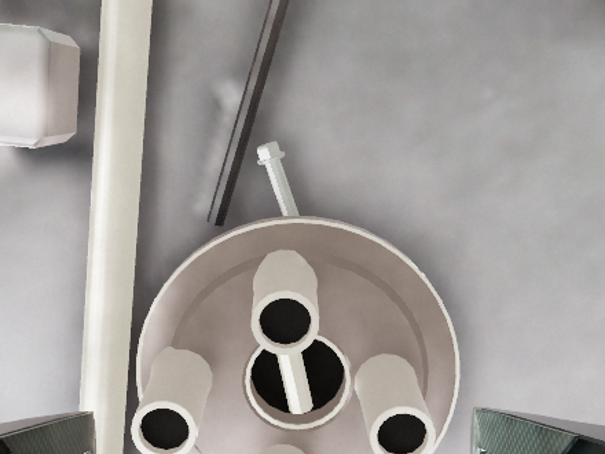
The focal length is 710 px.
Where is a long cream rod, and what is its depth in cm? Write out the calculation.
Position in the image: (129, 87)
Edges: (93, 144), (142, 147)
Span in the image = √((142 − 93)² + (147 − 144)²) = 49 px
Real span ≈ 1.3 cm
Distance from the camera = focal length × real span / span in the image = 710 × 1.3 / 49 = 18.8 cm
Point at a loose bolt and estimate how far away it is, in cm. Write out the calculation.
Position in the image: (278, 179)
Edges: (267, 143), (284, 215)
Span in the image = √((284 − 267)² + (215 − 143)²) = 74 px
Real span ≈ 2.2 cm
Distance from the camera = focal length × real span / span in the image = 710 × 2.2 / 74 = 21.1 cm
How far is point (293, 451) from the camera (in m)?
0.21
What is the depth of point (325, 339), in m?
0.20
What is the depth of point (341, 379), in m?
0.21
